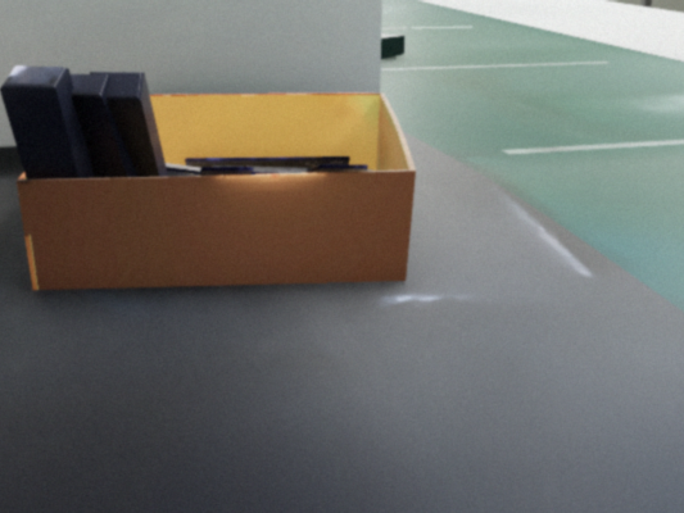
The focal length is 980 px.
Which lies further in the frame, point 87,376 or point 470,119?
point 470,119

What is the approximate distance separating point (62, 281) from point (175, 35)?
9.82 inches

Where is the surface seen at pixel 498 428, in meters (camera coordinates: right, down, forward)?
(0.053, 0.059, 0.333)

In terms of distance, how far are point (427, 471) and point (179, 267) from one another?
19.1 cm

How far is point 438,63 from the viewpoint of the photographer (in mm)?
1186

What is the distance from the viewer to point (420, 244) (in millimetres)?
523

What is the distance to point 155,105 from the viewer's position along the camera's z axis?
2.095 feet

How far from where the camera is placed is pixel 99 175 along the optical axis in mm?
466

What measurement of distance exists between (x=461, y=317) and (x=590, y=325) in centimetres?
5.6

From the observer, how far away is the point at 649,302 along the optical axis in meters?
0.445

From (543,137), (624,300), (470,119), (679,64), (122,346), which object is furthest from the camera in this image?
(679,64)

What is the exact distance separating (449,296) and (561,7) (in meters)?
1.666

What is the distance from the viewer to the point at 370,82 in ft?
2.278

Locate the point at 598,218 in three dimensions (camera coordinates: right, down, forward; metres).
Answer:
(0.150, -0.022, 0.572)

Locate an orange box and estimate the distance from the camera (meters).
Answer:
(199,228), 0.450 meters

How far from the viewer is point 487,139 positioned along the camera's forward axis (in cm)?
77.8

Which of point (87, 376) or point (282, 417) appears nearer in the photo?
point (282, 417)

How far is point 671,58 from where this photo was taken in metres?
1.248
